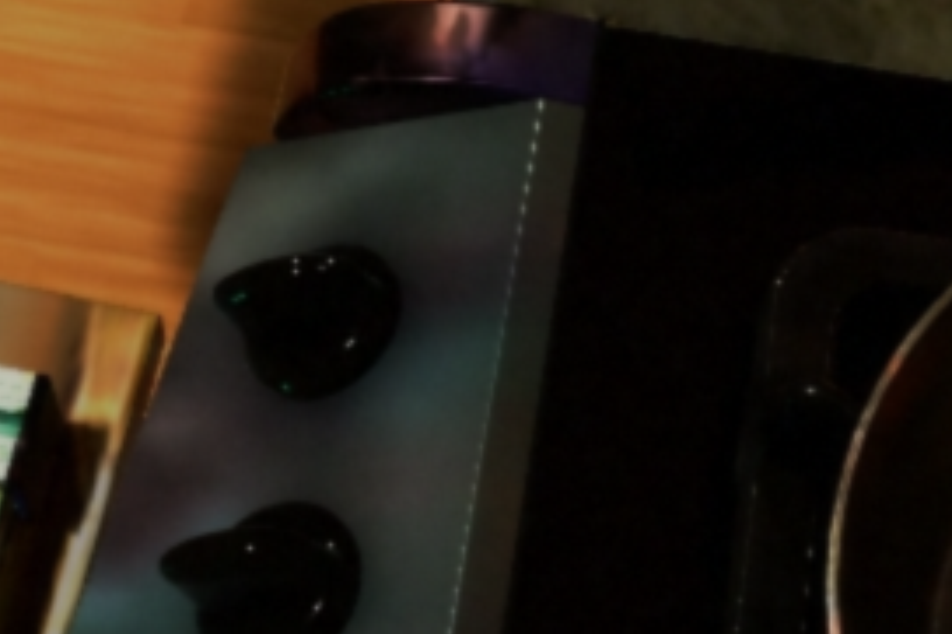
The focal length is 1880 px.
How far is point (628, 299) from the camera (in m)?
0.486
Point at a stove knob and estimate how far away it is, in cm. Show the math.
Pixel: (306, 562)
Endpoints: (196, 628), (360, 546)
Apparent size = sqrt((360 - 196)**2 + (628 - 546)**2) = 183 px
Real size ~ 4.7 cm
Depth = focal length * real size / apparent size = 1880 * 4.7 / 183 = 48.3 cm
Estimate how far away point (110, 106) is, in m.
1.574
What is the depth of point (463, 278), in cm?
49.2
